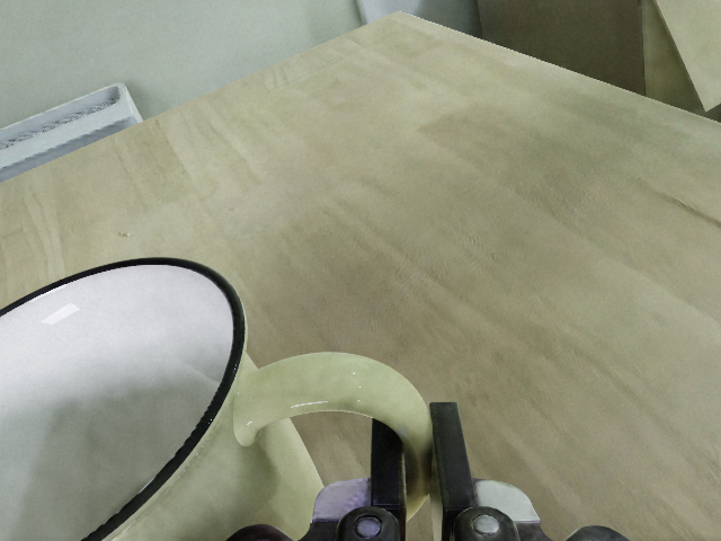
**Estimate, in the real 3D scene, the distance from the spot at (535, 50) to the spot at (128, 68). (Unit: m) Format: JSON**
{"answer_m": 0.92}

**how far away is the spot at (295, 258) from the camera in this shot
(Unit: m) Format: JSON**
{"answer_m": 0.40}

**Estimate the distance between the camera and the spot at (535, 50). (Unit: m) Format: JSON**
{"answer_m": 1.56}

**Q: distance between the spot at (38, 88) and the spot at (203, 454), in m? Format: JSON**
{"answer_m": 1.57}

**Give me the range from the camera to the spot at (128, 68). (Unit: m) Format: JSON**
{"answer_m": 1.55}

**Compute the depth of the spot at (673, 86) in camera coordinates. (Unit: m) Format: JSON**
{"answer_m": 1.31}

